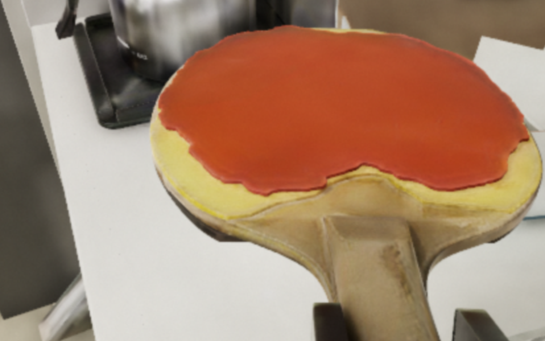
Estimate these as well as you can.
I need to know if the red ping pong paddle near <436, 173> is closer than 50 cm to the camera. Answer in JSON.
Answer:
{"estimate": true}
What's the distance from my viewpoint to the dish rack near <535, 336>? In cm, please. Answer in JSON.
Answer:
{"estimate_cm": 36.5}
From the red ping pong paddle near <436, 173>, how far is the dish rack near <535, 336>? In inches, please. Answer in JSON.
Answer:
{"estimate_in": 7.9}
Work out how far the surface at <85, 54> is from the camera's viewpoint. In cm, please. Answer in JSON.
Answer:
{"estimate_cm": 72.5}
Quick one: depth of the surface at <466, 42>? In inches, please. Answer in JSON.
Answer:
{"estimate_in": 26.1}
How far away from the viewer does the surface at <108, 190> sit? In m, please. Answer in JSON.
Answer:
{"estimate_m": 0.592}
